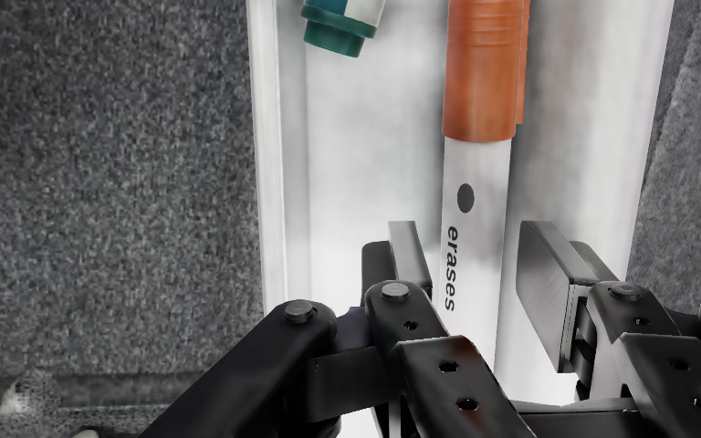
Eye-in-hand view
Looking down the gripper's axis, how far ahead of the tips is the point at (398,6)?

14 millimeters.

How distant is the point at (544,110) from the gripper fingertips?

It measures 44 millimeters.

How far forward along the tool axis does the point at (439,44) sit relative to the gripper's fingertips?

Approx. 16 millimeters.

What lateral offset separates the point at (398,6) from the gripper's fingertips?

That's 19 millimeters to the left.

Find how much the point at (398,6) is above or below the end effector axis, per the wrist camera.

Go 61 millimeters up.

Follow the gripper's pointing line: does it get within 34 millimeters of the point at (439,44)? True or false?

False.

